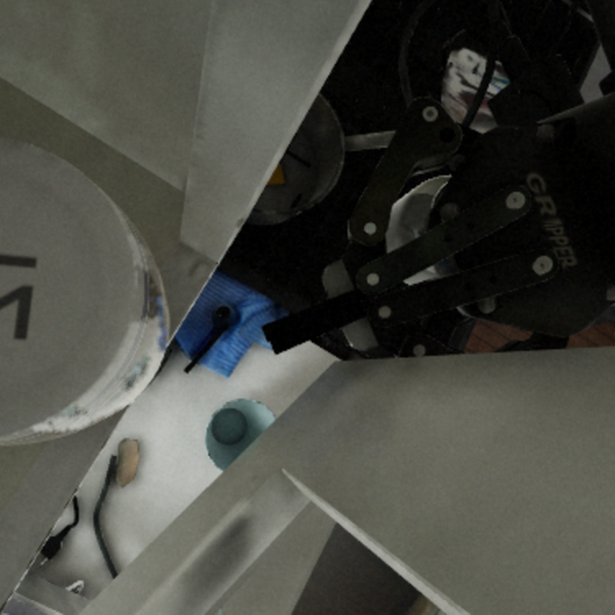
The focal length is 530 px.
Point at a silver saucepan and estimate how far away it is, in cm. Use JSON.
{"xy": [320, 140], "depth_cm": 74.4}
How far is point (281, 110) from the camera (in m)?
0.10
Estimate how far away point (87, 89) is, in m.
0.19
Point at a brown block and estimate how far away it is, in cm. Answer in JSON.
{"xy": [128, 469], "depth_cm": 69.3}
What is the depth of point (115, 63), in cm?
16.4
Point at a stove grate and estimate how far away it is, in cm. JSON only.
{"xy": [578, 2], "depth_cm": 92.7}
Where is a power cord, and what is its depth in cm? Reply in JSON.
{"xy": [56, 540], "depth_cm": 66.1}
